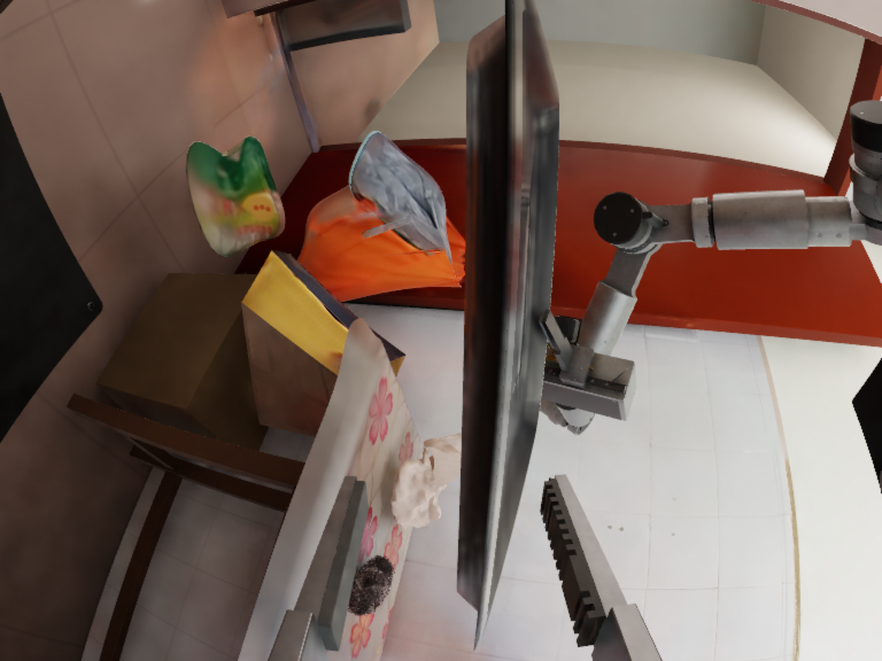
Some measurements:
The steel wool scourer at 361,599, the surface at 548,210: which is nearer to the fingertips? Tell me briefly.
It's the surface at 548,210 that's closer.

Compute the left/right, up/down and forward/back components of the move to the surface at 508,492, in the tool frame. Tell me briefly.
It's 43 millimeters right, 111 millimeters down and 143 millimeters forward.

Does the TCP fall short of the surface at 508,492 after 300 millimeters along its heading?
No.

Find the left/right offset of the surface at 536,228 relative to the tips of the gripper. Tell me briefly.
From here, 73 millimeters right.

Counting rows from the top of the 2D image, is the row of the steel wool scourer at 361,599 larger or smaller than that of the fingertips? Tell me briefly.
The row number is larger for the steel wool scourer at 361,599.

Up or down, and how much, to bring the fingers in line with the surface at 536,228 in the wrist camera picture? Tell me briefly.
Nudge it 63 millimeters up.

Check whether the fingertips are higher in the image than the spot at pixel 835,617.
Yes.

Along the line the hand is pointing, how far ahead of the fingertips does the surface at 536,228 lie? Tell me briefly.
Around 247 millimeters forward.

